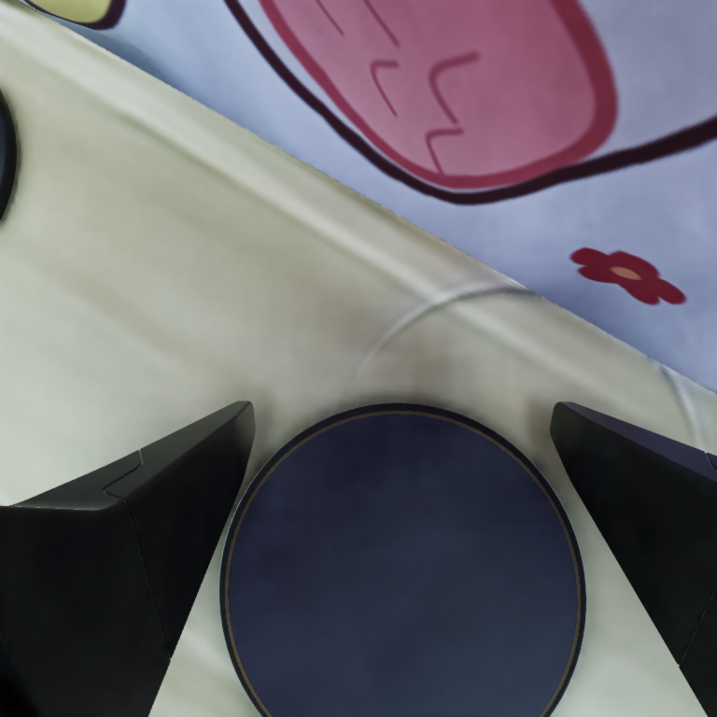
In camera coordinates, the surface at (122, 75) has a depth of 145 mm.
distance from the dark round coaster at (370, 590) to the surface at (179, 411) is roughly 84 mm
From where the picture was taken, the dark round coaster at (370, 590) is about 118 mm away.
